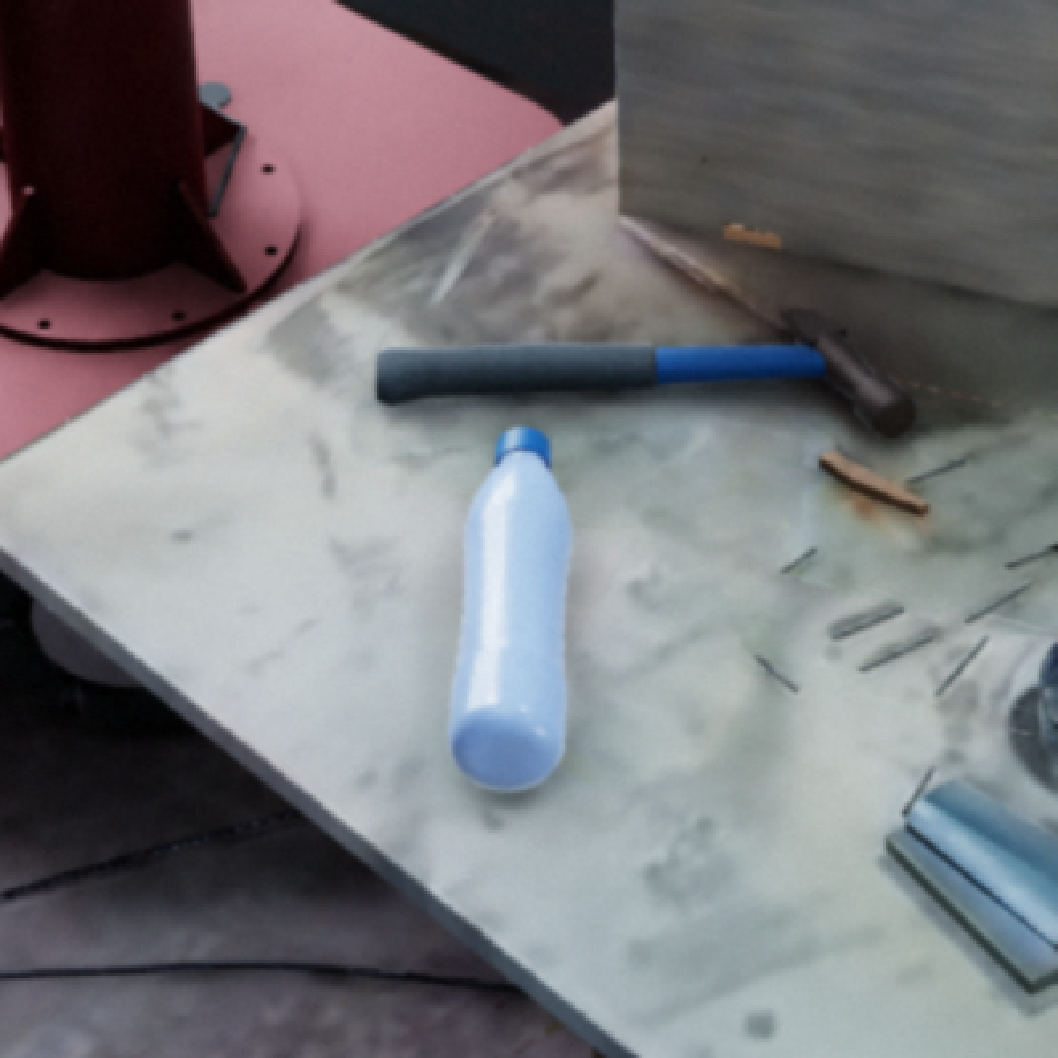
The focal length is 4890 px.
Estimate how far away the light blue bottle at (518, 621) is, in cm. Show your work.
Actual span: about 5.2 cm
Edges: (461, 618), (564, 624)
Span in pixels = sqrt((564 - 461)^2 + (624 - 618)^2) = 103 px
Distance from the camera = focal length * actual span / span in pixels = 4890 * 5.2 / 103 = 246.9 cm
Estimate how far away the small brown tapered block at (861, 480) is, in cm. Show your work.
Actual span: about 6.8 cm
Edges: (819, 457), (925, 515)
Span in pixels = sqrt((925 - 819)^2 + (515 - 457)^2) = 121 px
Distance from the camera = focal length * actual span / span in pixels = 4890 * 6.8 / 121 = 274.8 cm
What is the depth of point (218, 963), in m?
3.070
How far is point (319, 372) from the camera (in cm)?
268.9
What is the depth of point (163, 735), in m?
3.237
